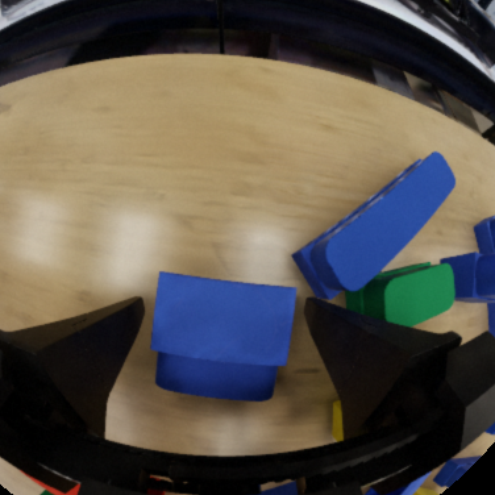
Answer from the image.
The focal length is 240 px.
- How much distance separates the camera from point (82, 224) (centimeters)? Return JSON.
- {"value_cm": 14.2}
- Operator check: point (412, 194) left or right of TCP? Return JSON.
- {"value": "right"}
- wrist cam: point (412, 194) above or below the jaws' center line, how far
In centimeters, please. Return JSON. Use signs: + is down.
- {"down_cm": -5.9}
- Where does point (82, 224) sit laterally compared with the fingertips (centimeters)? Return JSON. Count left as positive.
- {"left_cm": 9.6}
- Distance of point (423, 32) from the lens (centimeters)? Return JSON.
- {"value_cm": 16.4}
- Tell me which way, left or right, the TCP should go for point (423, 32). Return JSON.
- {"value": "right"}
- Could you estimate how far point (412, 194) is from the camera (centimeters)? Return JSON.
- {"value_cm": 10.6}
